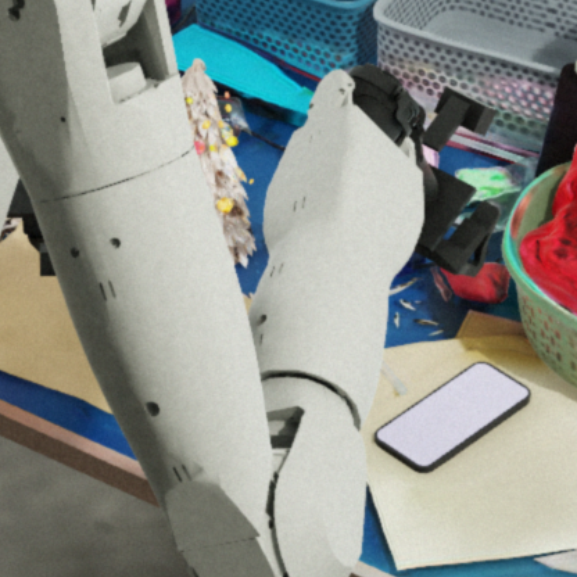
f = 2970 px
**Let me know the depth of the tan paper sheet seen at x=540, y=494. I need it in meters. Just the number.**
2.57

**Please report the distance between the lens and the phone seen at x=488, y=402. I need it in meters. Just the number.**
2.65

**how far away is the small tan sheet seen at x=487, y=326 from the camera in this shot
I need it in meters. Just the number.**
2.74

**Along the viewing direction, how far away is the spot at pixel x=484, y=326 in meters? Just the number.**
2.74

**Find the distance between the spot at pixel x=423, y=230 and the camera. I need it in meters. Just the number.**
2.43

